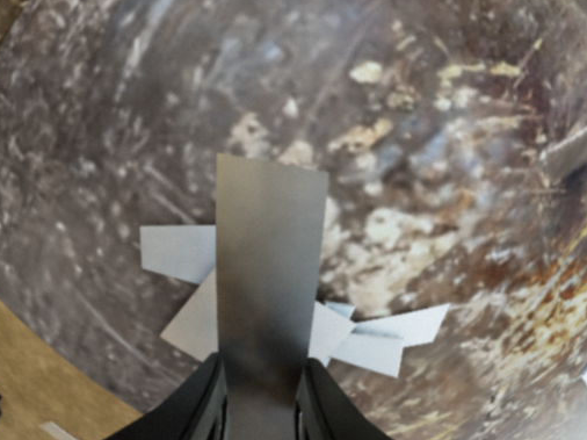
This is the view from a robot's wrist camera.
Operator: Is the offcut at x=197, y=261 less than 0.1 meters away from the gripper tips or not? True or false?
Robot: True.
